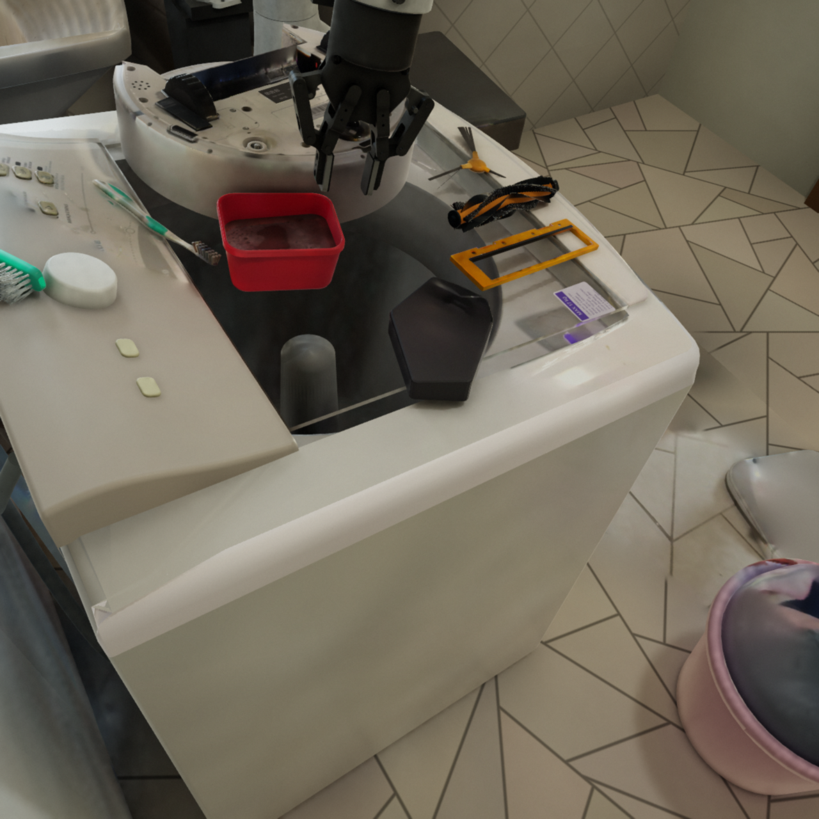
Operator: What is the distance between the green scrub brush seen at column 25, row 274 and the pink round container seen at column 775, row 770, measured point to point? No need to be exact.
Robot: 133 centimeters
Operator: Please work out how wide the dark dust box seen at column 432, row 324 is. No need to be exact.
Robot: 10 centimeters
